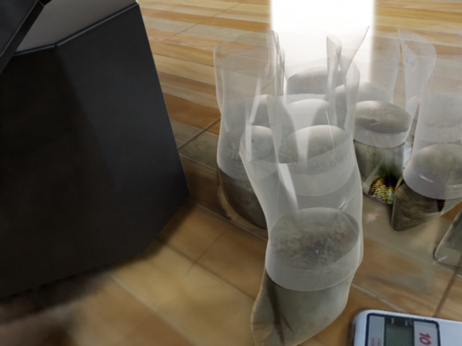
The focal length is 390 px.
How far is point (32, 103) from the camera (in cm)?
27.2
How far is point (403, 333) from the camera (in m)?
0.31
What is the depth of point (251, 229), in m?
0.45
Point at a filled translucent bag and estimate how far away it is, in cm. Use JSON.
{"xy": [300, 221], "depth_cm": 27.9}
